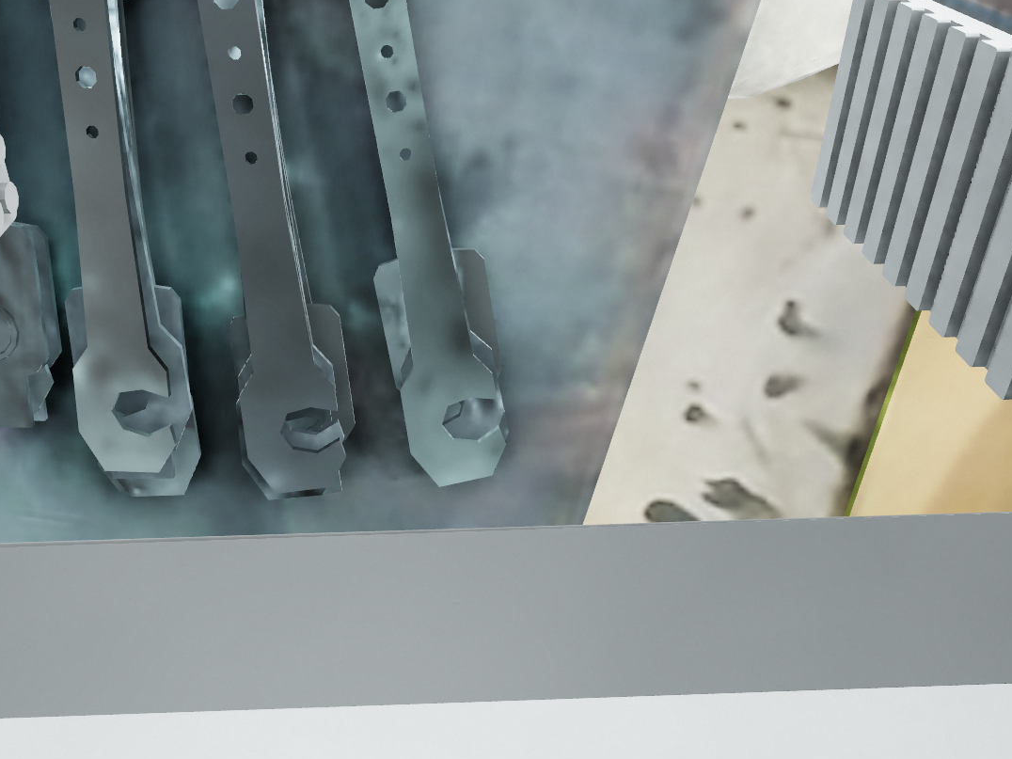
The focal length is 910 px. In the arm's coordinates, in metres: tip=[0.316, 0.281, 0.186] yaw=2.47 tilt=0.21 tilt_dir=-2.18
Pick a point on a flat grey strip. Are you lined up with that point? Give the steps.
Flat grey strip: pixel (114, 325)
Where the gripper would land: (418, 33)
Gap right in the image: about -0.075 m
Gap up in the image: about -0.066 m
Image right, in the arm's axes = (cos(yaw), sin(yaw)) = (cos(2.47), sin(2.47)) = (-0.783, 0.622)
Image up, in the arm's axes = (-sin(yaw), cos(yaw)) = (-0.622, -0.783)
Move = gap right * image right + gap up * image up = -0.075 * (-0.783, 0.622) + (-0.066) * (-0.622, -0.783) = (0.100, 0.005) m
Target = tip + move = (0.316, 0.281) + (0.100, 0.005) = (0.416, 0.286) m
Distance to move = sqrt(0.100^2 + 0.005^2) = 0.100 m
Lined up (within 0.02 m)? 0.100 >= 0.02, so no
